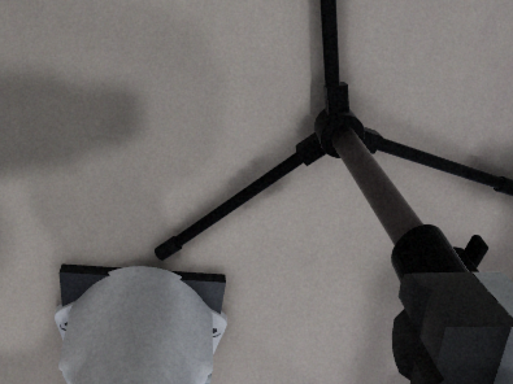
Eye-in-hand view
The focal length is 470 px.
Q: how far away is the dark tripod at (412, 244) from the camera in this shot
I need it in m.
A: 0.245
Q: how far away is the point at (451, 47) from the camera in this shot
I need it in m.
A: 0.394
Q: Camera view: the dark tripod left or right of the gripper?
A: right
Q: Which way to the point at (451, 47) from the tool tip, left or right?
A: right
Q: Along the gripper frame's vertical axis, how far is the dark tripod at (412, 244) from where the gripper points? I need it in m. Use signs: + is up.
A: -0.064
